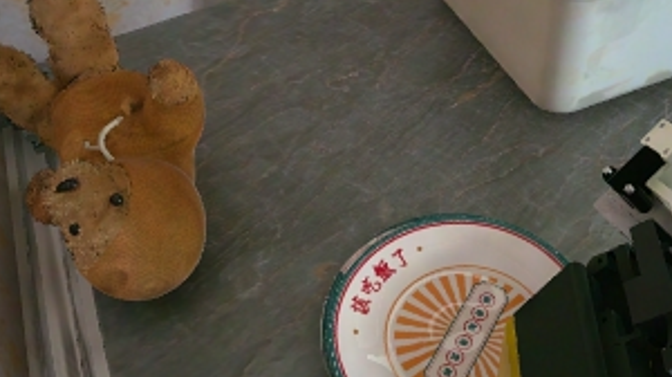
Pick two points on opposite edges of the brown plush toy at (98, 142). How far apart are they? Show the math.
Real size ≈ 17.8 cm
Edge pixels: (29, 212), (179, 62)
Size in pixels = √((179 − 29)² + (212 − 62)²) = 212 px
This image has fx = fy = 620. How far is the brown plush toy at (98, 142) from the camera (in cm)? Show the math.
Depth = focal length × real size ÷ size in pixels = 620 × 17.8 ÷ 212 = 52.1 cm
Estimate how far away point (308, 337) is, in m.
0.46
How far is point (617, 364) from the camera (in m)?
0.23
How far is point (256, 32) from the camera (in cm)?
71.9
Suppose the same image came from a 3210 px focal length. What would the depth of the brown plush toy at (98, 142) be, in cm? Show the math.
Depth = focal length × real size ÷ size in pixels = 3210 × 17.8 ÷ 212 = 269.5 cm
